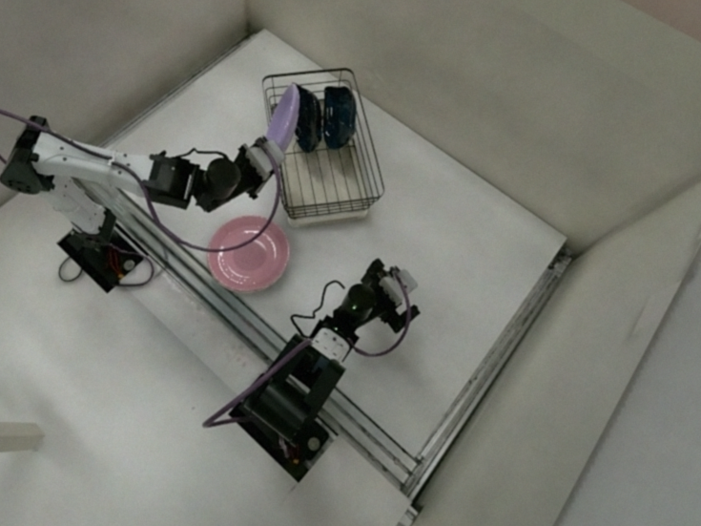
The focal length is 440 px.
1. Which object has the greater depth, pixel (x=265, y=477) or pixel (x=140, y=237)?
pixel (x=140, y=237)
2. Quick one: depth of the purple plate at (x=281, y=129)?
38.8 inches
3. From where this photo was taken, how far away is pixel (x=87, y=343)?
38.2 inches
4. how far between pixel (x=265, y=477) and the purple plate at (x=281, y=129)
29.9 inches
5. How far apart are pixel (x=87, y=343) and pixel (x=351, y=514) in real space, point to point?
27.2 inches
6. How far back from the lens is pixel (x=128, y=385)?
37.6 inches
